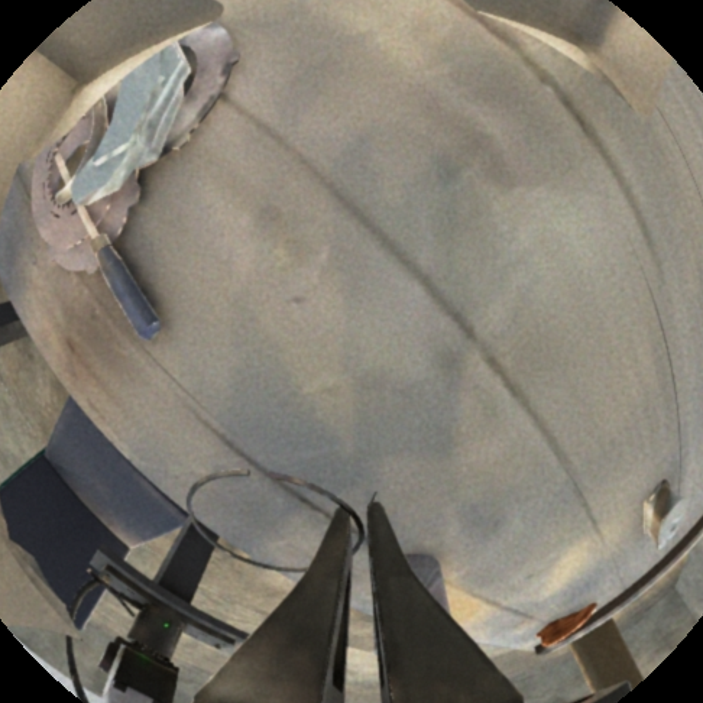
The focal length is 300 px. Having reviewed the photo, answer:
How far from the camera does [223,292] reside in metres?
0.129

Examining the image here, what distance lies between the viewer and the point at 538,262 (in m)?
0.121

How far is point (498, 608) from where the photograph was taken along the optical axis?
0.220m

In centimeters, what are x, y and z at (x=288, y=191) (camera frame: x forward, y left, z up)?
(11.6, 2.7, 6.9)

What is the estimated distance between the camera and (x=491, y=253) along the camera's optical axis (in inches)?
4.78

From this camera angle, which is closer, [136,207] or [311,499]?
[136,207]

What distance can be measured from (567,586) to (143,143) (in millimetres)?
528

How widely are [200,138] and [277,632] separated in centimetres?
17.8

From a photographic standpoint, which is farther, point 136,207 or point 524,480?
point 524,480

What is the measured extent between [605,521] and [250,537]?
312 mm

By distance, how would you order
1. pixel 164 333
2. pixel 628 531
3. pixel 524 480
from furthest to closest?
pixel 628 531 → pixel 524 480 → pixel 164 333

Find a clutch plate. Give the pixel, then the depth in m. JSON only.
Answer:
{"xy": [207, 93], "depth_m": 0.096}

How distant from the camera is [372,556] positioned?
0.200ft

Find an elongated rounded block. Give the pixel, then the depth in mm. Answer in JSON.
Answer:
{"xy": [653, 514], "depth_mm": 164}

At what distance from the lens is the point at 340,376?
0.460ft

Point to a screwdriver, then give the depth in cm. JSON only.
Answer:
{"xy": [148, 321], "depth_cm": 12.2}

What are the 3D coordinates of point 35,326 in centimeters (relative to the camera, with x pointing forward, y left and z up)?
(13.5, 23.4, 2.0)

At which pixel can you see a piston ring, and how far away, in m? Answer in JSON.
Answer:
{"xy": [246, 473], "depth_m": 0.072}

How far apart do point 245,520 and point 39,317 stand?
0.210 m

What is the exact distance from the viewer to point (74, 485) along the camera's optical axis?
546mm

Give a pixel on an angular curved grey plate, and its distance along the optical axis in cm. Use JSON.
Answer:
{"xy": [129, 128], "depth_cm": 7.7}

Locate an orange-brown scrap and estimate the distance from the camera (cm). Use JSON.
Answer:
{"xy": [551, 631], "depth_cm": 23.4}

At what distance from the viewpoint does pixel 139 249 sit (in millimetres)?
122
